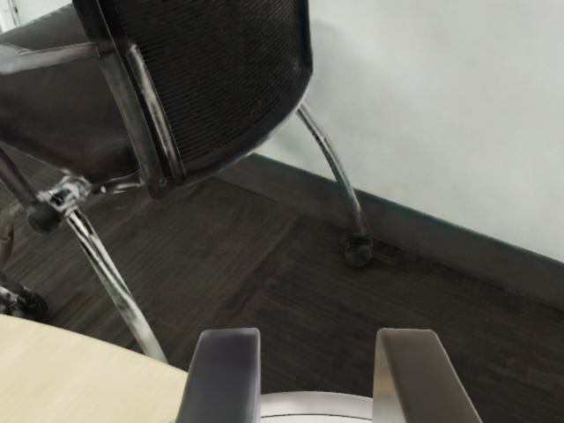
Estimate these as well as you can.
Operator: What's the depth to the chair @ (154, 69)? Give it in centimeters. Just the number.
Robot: 74.3
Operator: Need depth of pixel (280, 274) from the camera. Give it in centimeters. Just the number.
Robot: 133.4
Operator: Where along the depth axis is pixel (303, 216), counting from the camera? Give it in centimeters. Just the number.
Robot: 146.8
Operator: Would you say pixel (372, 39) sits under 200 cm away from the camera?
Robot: Yes
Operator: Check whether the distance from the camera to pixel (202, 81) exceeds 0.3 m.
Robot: Yes
